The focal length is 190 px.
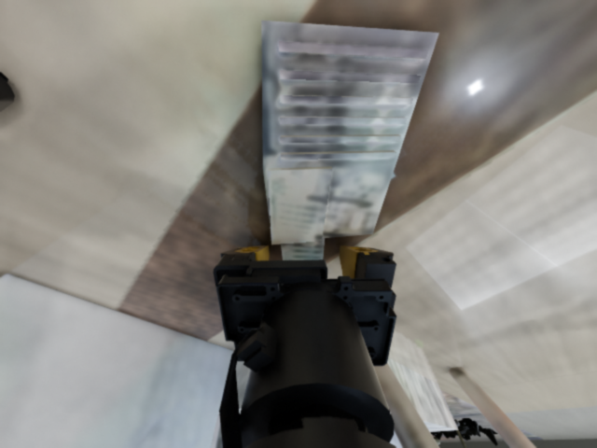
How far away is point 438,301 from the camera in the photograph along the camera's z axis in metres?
0.27

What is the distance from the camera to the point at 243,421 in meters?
0.07

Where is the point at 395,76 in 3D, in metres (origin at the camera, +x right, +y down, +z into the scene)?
(0.050, -0.075, 0.095)

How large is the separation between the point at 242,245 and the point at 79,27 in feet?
0.57

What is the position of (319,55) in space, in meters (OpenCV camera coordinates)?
(0.011, -0.084, 0.093)

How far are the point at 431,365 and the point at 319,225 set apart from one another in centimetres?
53.8

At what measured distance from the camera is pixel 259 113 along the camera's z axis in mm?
124

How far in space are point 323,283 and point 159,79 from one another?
0.518 feet

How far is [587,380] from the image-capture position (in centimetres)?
51.3

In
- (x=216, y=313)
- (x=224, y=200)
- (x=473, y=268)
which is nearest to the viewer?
(x=224, y=200)

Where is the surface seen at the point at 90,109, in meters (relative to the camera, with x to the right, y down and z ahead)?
(-0.138, -0.076, 0.123)

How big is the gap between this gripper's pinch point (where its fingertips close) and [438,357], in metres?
0.45

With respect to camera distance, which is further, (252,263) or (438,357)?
(438,357)

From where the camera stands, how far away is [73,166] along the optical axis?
14.8 cm

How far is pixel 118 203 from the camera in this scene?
0.553ft

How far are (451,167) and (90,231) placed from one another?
1.114 feet

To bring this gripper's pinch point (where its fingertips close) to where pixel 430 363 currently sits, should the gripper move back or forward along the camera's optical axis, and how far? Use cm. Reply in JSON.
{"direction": "forward", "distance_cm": 23.4}

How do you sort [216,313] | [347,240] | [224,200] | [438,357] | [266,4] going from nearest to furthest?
1. [266,4]
2. [224,200]
3. [347,240]
4. [216,313]
5. [438,357]

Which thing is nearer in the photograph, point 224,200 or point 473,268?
point 224,200

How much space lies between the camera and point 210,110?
12.3cm

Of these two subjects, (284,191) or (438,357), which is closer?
(284,191)

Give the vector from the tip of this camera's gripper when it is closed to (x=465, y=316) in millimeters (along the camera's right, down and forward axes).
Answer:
(258, 116, 91)

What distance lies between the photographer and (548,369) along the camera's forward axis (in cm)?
45.5

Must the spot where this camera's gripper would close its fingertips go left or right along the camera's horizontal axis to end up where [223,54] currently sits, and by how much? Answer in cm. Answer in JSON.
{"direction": "left", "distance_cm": 4.9}

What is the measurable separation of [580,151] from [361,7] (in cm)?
19.0

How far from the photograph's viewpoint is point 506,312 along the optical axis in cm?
28.4

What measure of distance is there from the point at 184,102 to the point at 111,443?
0.40 m
